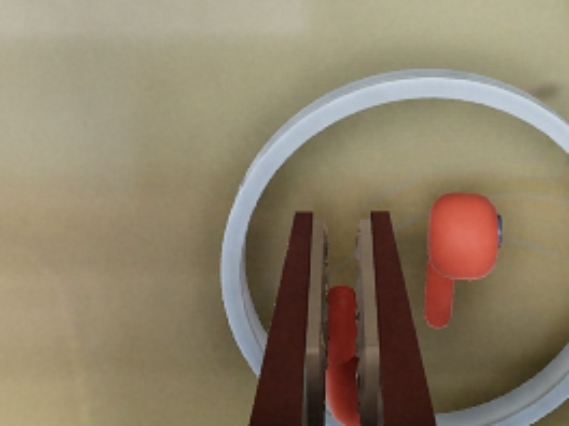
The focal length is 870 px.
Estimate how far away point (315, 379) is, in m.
0.129
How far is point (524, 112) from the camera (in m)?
0.173
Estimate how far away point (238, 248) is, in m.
0.181
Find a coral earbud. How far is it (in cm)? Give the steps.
Pixel: (462, 222)
Opposite edges: (429, 259), (495, 262)
Apparent size = sqrt((495 - 429)^2 + (262 - 259)^2) = 66 px
Physical size: about 1.3 cm
Distance = focal length * physical size / apparent size = 870 * 1.3 / 66 = 17.1 cm
